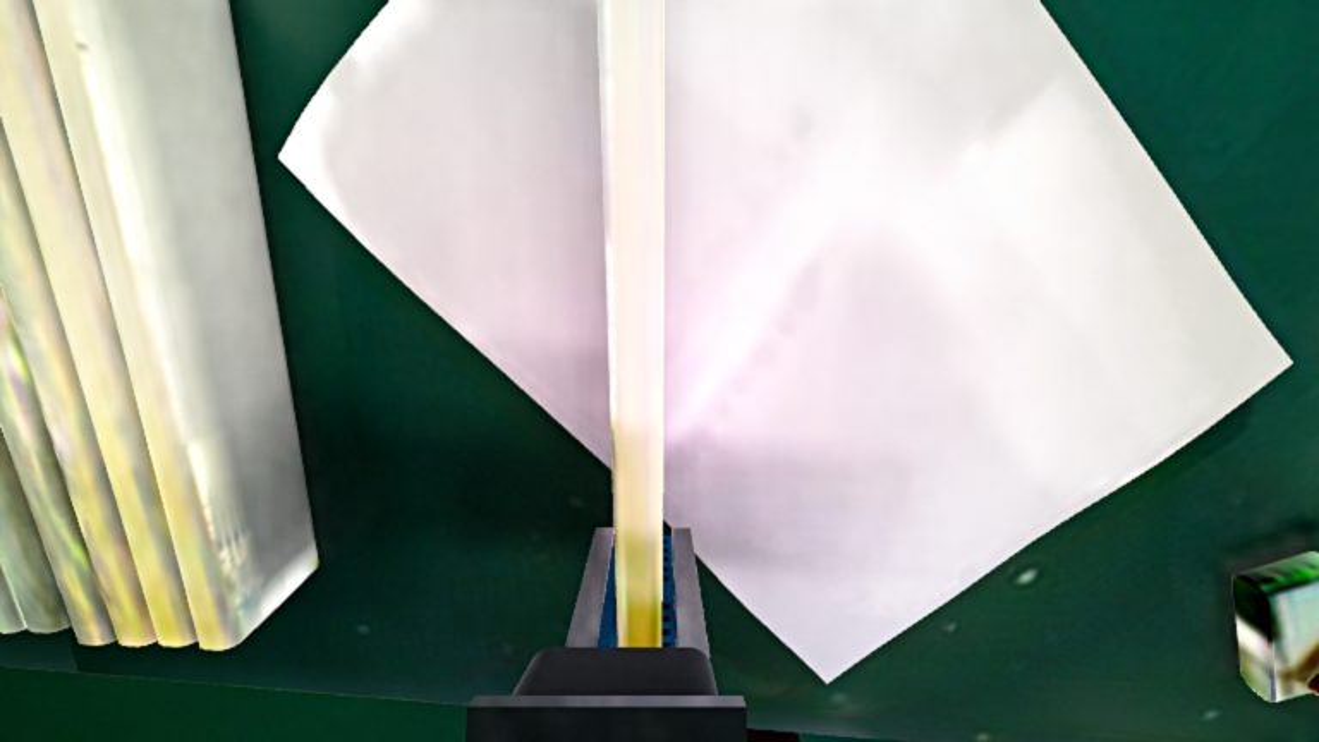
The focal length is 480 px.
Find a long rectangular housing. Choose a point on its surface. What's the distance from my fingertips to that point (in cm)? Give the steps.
Where the fingertips would meet: pixel (643, 560), depth ≈ 15.2 cm
Long rectangular housing: pixel (638, 474), depth ≈ 10.7 cm
Forward = object depth − fingertip depth = 10.7 − 15.2 = -4.5 cm
Right of the fingertips ≈ 0.0 cm
Down from the fingertips ≈ -3.7 cm
Distance = √(forward² + right² + down²) = √((-4.5)² + 0.0² + (-3.7)²) = 5.8 cm
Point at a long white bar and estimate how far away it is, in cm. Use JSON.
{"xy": [234, 428], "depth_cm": 14.1}
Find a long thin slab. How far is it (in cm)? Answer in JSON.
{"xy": [57, 509], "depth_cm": 13.2}
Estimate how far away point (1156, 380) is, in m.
0.158
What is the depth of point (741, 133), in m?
0.137
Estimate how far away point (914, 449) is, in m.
0.166
